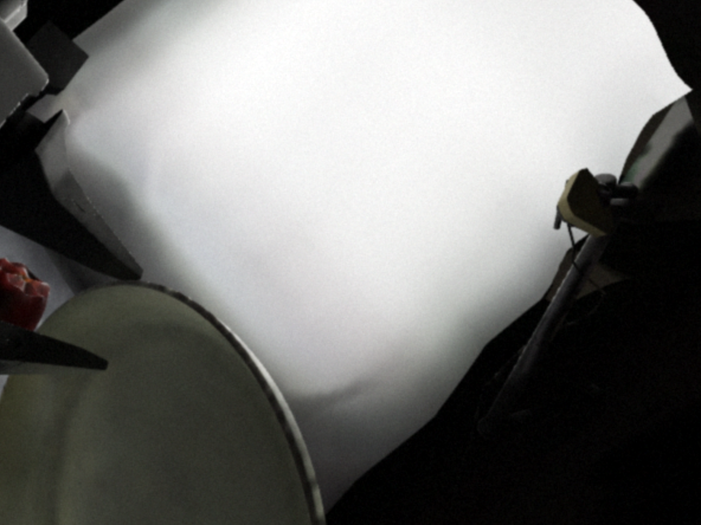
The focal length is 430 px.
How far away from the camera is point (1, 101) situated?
0.337 feet

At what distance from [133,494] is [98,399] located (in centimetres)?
4.9

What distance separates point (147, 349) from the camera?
20.0 centimetres

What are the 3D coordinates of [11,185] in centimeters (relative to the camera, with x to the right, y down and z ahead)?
(-13.6, -3.1, 16.7)

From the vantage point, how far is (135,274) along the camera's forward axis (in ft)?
0.670

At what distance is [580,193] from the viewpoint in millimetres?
326

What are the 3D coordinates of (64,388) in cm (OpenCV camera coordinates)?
(-14.7, 6.4, 21.8)

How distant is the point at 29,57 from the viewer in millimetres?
112

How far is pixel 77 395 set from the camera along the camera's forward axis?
219 mm

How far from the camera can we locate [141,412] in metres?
0.198

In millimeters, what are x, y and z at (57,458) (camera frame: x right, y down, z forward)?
(-152, 101, 221)

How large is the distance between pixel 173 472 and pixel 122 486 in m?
0.035

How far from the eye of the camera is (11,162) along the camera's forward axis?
0.162 m

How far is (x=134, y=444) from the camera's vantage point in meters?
0.198
